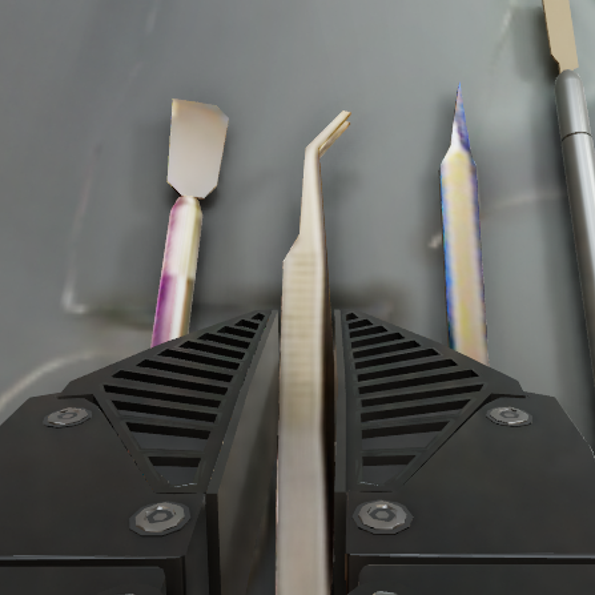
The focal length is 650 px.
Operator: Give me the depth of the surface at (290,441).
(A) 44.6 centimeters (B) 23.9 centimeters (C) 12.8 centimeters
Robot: C
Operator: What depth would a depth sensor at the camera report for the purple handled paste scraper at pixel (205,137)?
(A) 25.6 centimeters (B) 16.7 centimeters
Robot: B
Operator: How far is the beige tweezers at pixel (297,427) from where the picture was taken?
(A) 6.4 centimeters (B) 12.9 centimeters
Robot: B
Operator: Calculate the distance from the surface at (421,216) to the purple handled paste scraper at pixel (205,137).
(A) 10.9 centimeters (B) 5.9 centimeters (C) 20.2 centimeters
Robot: B
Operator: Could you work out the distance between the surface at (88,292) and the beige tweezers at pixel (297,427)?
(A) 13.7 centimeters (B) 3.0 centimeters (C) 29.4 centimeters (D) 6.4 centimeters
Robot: D
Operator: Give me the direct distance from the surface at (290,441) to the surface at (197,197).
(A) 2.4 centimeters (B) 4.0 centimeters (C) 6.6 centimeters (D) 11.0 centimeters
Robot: C
